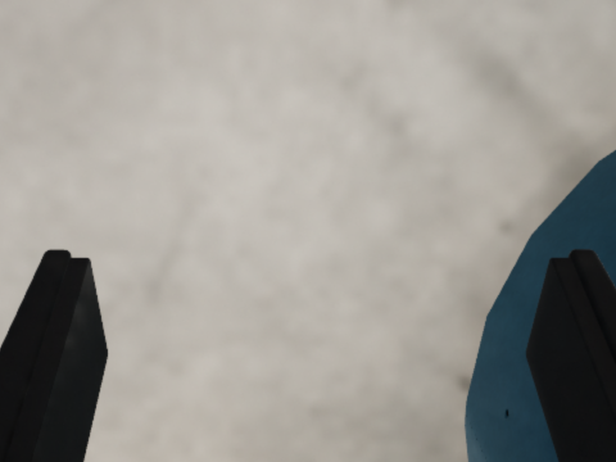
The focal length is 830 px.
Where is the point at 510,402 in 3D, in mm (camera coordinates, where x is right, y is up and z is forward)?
(133, -113, 548)

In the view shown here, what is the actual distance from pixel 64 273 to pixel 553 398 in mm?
78

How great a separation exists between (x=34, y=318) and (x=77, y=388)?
0.50 inches

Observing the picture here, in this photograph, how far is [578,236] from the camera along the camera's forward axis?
552mm

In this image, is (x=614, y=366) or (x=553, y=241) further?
(x=553, y=241)

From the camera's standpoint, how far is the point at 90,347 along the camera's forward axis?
12.9 cm

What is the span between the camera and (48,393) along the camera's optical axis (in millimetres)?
106

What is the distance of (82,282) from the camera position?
0.406 feet

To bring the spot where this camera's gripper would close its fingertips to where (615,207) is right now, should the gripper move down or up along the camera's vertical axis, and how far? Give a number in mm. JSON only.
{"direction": "up", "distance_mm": 28}

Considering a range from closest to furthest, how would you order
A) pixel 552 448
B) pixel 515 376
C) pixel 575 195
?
1. pixel 552 448
2. pixel 515 376
3. pixel 575 195

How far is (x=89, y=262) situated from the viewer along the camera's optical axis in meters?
0.128

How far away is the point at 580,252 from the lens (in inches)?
5.12

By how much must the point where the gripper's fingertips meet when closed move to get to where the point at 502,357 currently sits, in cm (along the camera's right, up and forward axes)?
(13.4, -7.6, 44.2)

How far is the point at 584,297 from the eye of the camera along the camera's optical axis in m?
0.123

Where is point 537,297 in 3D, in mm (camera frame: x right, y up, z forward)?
(154, -45, 561)

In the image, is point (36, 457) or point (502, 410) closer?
point (36, 457)

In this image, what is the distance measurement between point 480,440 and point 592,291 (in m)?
0.505

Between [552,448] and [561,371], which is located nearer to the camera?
[561,371]

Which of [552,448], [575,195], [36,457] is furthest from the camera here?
[575,195]

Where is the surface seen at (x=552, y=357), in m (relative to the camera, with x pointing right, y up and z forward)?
(0.038, -0.020, 0.129)

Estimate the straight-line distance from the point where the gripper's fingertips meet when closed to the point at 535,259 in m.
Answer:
0.479

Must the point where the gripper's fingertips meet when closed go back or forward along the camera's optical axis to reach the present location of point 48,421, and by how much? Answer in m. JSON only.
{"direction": "back", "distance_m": 0.031}

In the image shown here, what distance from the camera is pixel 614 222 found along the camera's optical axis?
52.4 centimetres

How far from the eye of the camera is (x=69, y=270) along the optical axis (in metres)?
0.126

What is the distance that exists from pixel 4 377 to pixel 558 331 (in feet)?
0.264
